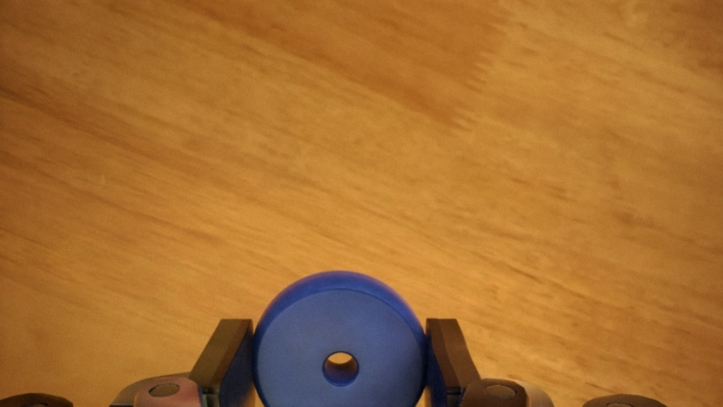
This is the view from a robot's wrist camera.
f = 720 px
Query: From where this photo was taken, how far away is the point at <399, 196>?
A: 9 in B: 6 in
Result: A: 9 in
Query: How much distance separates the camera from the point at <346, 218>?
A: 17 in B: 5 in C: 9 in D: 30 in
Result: C: 9 in
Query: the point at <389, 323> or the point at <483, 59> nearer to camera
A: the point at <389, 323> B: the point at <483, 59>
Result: A: the point at <389, 323>
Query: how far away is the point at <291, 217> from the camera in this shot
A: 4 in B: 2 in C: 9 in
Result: C: 9 in
